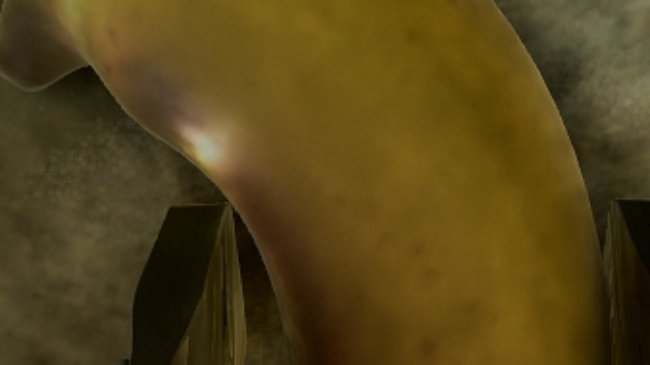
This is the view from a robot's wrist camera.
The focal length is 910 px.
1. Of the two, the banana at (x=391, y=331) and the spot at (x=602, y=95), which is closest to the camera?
The banana at (x=391, y=331).
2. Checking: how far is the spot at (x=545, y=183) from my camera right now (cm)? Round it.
8 centimetres.
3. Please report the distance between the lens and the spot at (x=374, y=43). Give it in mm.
76 millimetres.
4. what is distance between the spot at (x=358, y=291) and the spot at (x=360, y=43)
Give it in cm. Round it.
2 centimetres.
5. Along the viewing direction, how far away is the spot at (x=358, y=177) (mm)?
77 millimetres.
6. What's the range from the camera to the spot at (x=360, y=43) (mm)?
76 millimetres.
